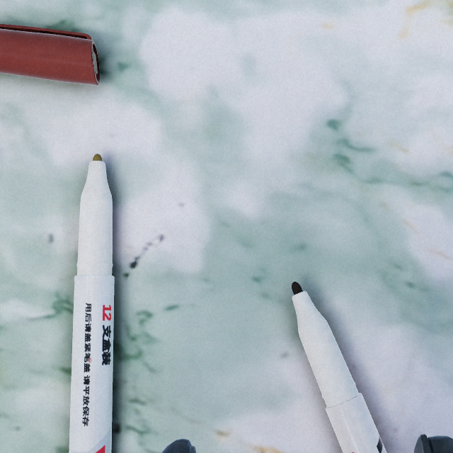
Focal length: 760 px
[INFO] fingertip approach offset of point (x=311, y=51): 13.9 centimetres
[INFO] the brown pen cap at pixel (x=63, y=54) distance (gripper tips): 14.1 centimetres
[INFO] gripper advance to level with the white pen at pixel (x=89, y=397): 6.7 centimetres
[INFO] the white pen at pixel (x=89, y=397) L/R of the jaws: left
[INFO] lens-to-point (x=164, y=102) distance: 21.0 centimetres
